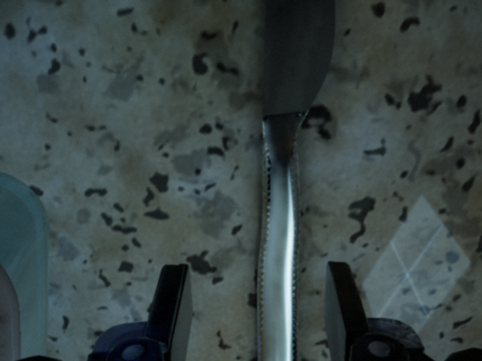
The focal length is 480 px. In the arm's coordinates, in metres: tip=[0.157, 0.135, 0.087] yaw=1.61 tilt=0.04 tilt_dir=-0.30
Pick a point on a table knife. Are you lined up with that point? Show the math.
Table knife: at (298, 45)
Where the gripper would land: (256, 231)
Offset right in the picture ≈ 0.014 m
Offset up in the picture ≈ 0.068 m
Picture right, in the arm's axes = (cos(yaw), sin(yaw)) = (cos(1.61), sin(1.61)) = (-0.039, 0.999)
Picture up, in the arm's axes = (-sin(yaw), cos(yaw)) = (-0.999, -0.039)
Move = offset right × picture right + offset up × picture up = 0.014 × (-0.039, 0.999) + 0.068 × (-0.999, -0.039) = (-0.068, 0.011) m
Goal = tip + move = (0.157, 0.135) + (-0.068, 0.011) = (0.089, 0.146) m
Distance to move = √((-0.068)² + 0.011²) = 0.069 m
Lined up (within 0.02 m)? 0.069 ≥ 0.02, so no
